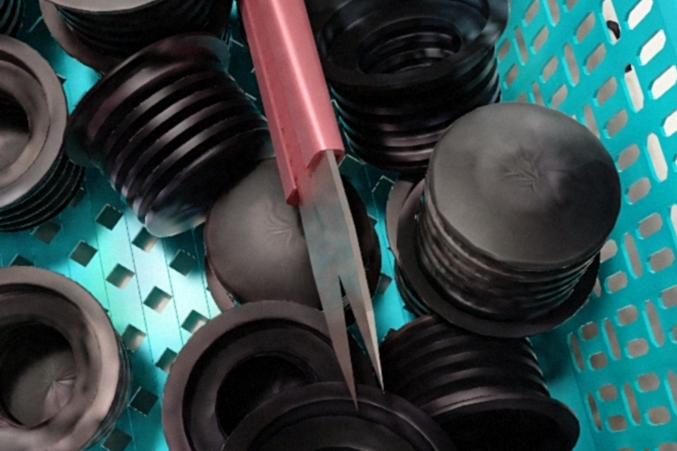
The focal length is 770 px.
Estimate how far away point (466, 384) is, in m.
0.132
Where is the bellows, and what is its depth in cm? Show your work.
Position in the image: (484, 203)
Edge pixels: (469, 332), (546, 106)
Span in the image = √((546 - 469)² + (332 - 106)²) = 239 px
Actual span ≈ 4.1 cm
Distance from the camera = focal length · actual span / span in the image = 770 · 4.1 / 239 = 13.2 cm
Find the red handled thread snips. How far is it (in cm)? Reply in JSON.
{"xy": [282, 39], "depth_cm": 13.0}
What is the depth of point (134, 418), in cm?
16.0
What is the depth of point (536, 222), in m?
0.120
